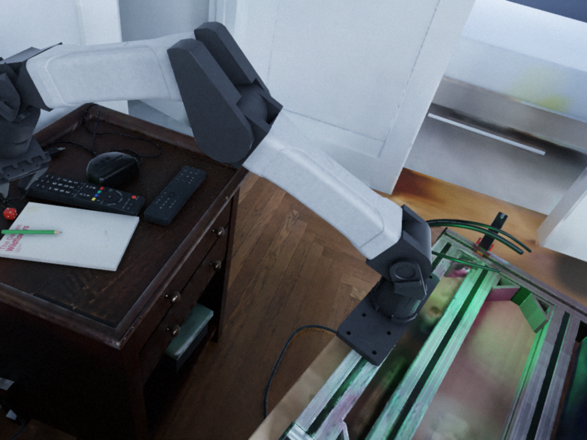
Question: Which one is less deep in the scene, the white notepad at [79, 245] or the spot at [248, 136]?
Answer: The spot at [248, 136]

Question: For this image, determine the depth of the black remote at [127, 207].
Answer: 763 mm

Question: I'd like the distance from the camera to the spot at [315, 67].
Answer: 1852 mm

